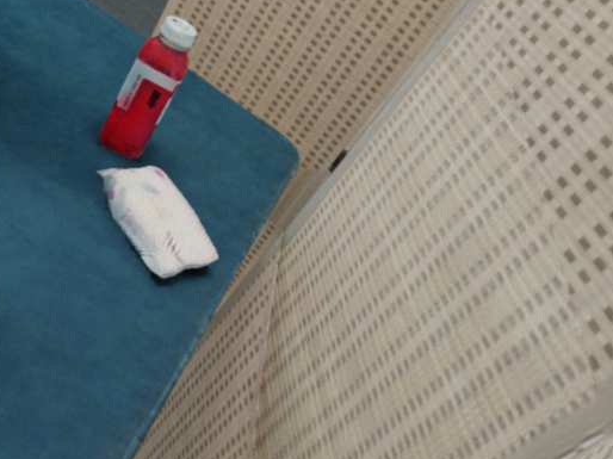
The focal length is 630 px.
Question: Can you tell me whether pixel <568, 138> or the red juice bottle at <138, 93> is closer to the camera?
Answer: pixel <568, 138>

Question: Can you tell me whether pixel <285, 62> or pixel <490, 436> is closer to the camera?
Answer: pixel <490, 436>

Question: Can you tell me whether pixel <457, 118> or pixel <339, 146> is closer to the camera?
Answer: pixel <457, 118>

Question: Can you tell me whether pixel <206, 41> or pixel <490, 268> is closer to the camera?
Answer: pixel <490, 268>

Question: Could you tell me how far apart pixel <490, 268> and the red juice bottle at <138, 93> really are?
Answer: 442 millimeters

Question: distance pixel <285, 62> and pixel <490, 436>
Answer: 991 millimeters

